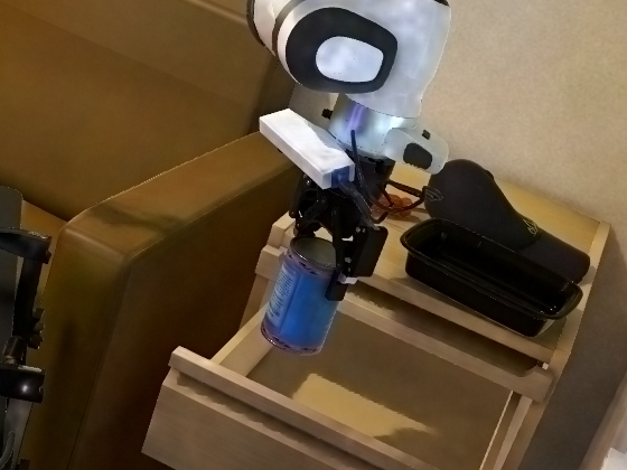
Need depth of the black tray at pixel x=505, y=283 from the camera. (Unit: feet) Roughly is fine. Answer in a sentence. The camera is 5 ft from the black tray at pixel x=505, y=283.
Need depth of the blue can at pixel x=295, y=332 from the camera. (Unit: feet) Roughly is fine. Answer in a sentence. The camera is 4 ft from the blue can at pixel x=295, y=332.
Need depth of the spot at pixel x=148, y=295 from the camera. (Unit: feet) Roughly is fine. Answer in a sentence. The camera is 5 ft from the spot at pixel x=148, y=295.
